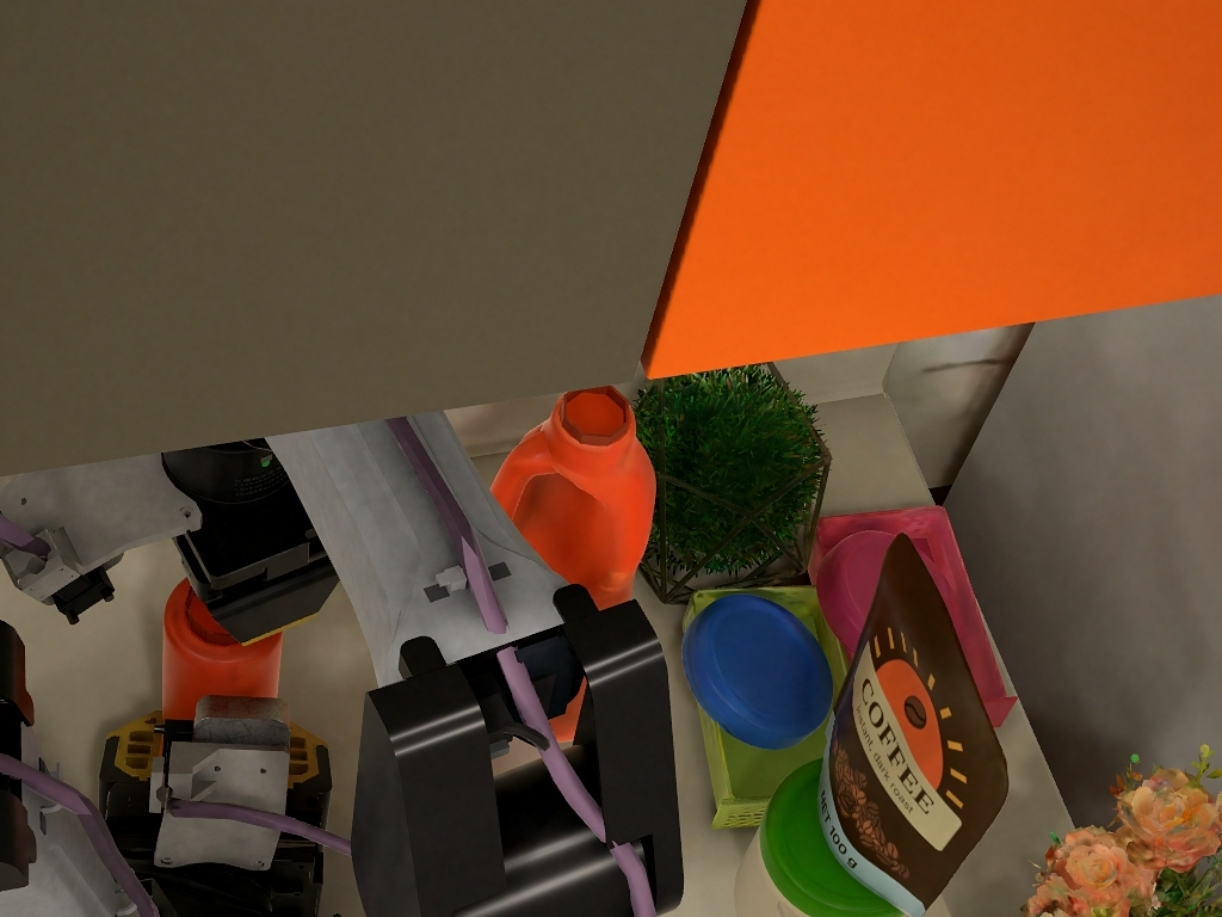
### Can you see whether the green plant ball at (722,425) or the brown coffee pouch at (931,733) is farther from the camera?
the green plant ball

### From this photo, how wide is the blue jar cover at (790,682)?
8cm

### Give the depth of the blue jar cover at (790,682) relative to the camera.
127cm

